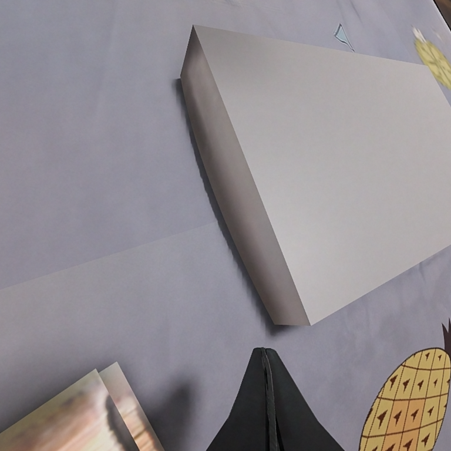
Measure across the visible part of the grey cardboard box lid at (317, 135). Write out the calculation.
Physical size ≈ 18.6 cm
Opposite edges: (262, 36), (396, 275)
Apparent size = sqrt((396 - 262)^2 + (275 - 36)^2) = 274 px
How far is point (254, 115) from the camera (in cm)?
16.1
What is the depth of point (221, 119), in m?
0.157
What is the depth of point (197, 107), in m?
0.175
